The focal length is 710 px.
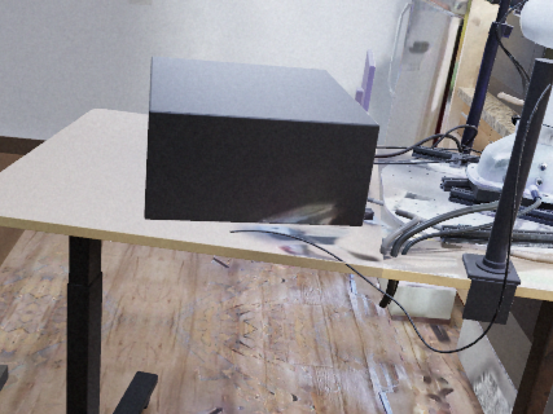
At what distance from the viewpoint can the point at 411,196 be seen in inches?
57.57

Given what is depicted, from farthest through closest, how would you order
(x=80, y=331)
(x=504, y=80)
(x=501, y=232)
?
(x=504, y=80) > (x=80, y=331) > (x=501, y=232)

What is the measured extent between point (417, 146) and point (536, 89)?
0.65 m

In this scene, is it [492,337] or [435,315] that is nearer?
[492,337]

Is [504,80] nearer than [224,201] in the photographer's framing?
No

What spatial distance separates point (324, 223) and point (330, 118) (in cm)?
19.4

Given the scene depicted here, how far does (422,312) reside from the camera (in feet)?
9.31

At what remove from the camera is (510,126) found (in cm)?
249.2

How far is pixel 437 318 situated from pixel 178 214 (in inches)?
72.78

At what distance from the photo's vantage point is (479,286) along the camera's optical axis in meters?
1.17

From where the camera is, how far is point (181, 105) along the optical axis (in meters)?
1.22

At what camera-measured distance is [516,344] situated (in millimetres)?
2089

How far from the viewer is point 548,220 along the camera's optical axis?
139.1 centimetres

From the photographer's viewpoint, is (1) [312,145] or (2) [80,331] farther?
(2) [80,331]

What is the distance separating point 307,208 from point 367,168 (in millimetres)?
129

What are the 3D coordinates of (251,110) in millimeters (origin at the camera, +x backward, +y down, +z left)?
(-1240, -168, 43)

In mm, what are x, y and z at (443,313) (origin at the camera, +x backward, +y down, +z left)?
(-2843, 430, -672)

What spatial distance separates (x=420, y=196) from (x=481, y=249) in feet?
0.76

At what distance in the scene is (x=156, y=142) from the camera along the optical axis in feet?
3.92

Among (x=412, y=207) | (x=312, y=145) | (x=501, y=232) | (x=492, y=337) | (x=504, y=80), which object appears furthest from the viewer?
(x=504, y=80)

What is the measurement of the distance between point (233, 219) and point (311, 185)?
15.1 cm

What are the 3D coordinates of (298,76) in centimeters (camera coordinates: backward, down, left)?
(-153.8, -28.2, -4.8)

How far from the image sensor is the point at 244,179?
124.4 centimetres
